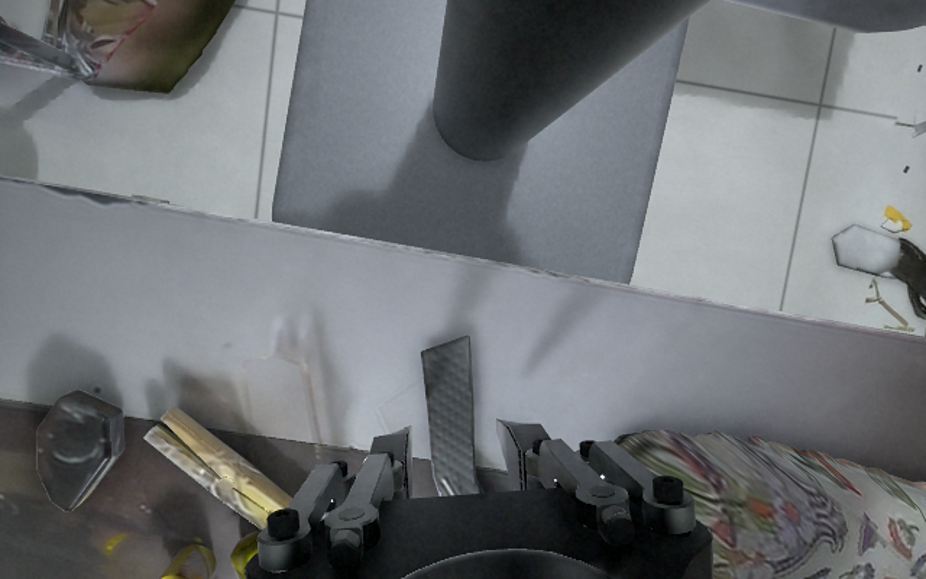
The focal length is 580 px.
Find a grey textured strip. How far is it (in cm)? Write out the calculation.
Position in the image: (447, 397)
Opposite edges: (428, 418), (474, 414)
Span in the image = √((474 - 428)² + (418 - 414)²) = 46 px
Real span ≈ 1.9 cm
Distance = focal length · real span / span in the image = 580 · 1.9 / 46 = 24.0 cm
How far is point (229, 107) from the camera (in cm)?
93.8
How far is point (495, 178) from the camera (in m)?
0.73
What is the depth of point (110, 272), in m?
0.23
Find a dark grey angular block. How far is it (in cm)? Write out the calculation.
Position in the image: (88, 445)
Opposite edges: (41, 422), (108, 471)
Span in the image = √((108 - 41)² + (471 - 422)²) = 83 px
Real span ≈ 3.0 cm
Distance = focal length · real span / span in the image = 580 · 3.0 / 83 = 21.0 cm
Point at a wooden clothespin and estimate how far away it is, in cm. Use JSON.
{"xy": [246, 492], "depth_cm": 22.7}
